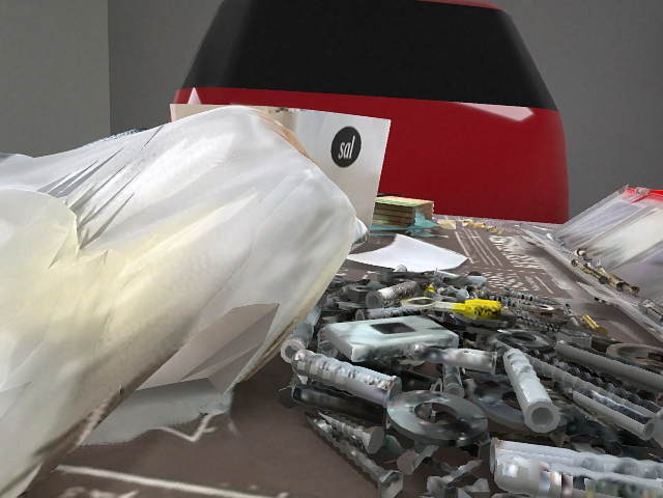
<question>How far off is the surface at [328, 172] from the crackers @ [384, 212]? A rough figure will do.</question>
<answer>16 cm</answer>
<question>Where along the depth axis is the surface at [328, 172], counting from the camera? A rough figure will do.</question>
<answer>35 cm</answer>
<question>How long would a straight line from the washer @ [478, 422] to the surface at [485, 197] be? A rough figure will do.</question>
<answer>188 cm</answer>
